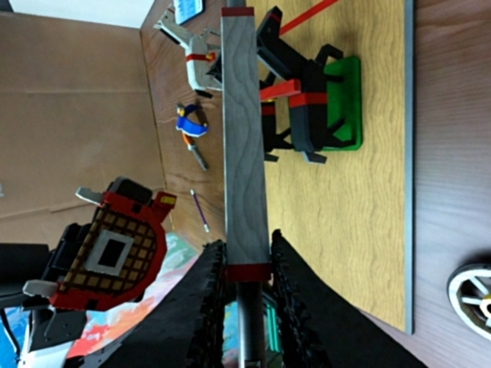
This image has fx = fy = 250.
- Gripper-to-white horse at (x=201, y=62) alignment offset, please.
a: left by 6.6 cm, down by 4.2 cm
b: right by 6.6 cm, down by 4.2 cm
c: right by 6.6 cm, up by 4.2 cm
d: left by 6.6 cm, up by 4.2 cm
- d
- How far off are the gripper fingertips from the white wheel?
a: 53.3 cm
b: 11.6 cm
c: 114.5 cm
d: 24.8 cm
- d
- to get to the tyre, which way does the gripper go and how far on each axis
a: right by 20.3 cm, up by 8.7 cm, forward by 6.6 cm
b: left by 20.3 cm, down by 8.7 cm, forward by 6.6 cm
c: right by 20.3 cm, down by 8.7 cm, forward by 6.6 cm
d: left by 20.3 cm, up by 8.7 cm, forward by 6.6 cm
- c
- How far sideways must you move the gripper to be aligned with the checkered floor panel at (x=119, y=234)?
a: left by 9.2 cm
b: right by 9.2 cm
- a
